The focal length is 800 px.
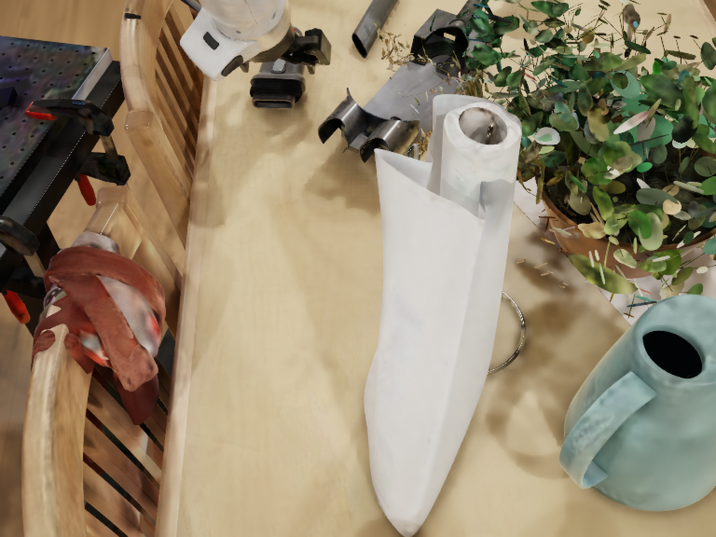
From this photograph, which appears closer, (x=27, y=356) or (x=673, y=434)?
(x=673, y=434)

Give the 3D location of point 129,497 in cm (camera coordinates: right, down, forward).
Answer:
(-41.3, 41.3, 144.9)

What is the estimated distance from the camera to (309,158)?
102.3 cm

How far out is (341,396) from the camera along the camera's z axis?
0.80 meters

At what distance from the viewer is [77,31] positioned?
252.1 cm

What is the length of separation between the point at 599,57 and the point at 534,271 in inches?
9.61

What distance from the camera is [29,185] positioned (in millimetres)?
971

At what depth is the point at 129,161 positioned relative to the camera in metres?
2.12

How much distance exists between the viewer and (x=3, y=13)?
2.60m

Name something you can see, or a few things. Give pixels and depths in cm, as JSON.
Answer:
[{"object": "wire stand", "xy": [522, 343], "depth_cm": 82.1}, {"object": "red cloth", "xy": [87, 293], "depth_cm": 74.7}, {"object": "dark grey tube", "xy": [378, 16], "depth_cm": 118.3}, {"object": "white paper bag", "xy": [458, 231], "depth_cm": 61.5}, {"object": "potted green plant", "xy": [634, 227], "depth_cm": 74.2}, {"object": "dining chair", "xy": [60, 422], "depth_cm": 68.4}]

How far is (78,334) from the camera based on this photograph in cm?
73.6

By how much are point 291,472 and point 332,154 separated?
43.7 cm

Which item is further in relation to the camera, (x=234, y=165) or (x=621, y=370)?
(x=234, y=165)

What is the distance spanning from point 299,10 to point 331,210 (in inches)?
16.96

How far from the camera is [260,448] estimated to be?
0.77 meters

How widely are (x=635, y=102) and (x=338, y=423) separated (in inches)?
16.62

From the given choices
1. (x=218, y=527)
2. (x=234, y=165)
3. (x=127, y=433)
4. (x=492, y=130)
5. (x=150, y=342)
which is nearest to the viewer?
(x=492, y=130)

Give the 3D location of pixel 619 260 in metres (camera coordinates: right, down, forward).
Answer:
(0.246, -0.007, 0.756)
